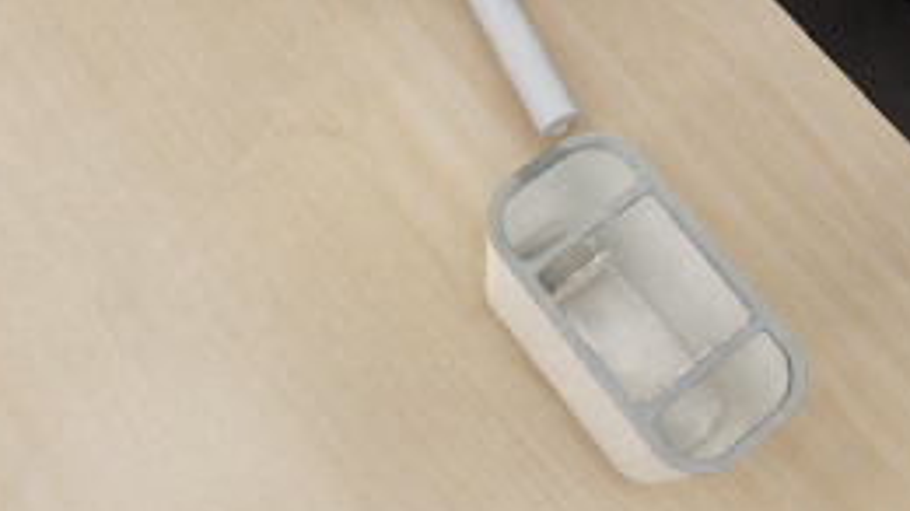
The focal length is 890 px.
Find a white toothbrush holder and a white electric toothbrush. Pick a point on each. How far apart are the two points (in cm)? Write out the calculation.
White toothbrush holder: pixel (708, 390), depth ≈ 47.2 cm
White electric toothbrush: pixel (519, 50), depth ≈ 49.6 cm
Gap across the image ≈ 21.2 cm
Depth gap = 49.6 - 47.2 = 2.4 cm
Distance = sqrt(gap across the image^2 + depth gap^2) = sqrt(21.2^2 + 2.4^2) = 21.3 cm
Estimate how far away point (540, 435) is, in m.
0.457
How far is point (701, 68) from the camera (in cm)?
53.4
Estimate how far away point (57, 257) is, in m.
0.455
